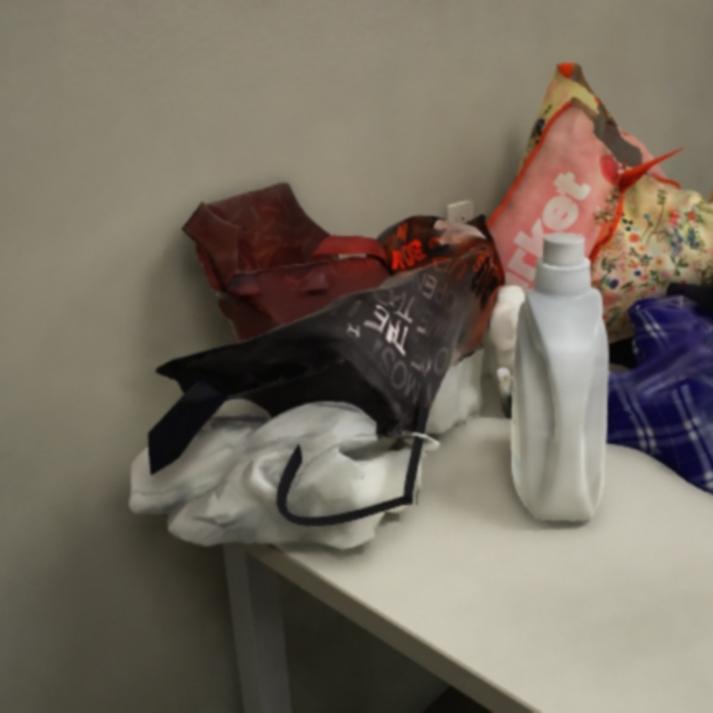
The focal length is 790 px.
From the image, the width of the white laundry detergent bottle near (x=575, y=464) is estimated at 3.9 inches.
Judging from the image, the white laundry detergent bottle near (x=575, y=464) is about 10.7 inches long.
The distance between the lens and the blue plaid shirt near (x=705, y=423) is 37.2 inches.
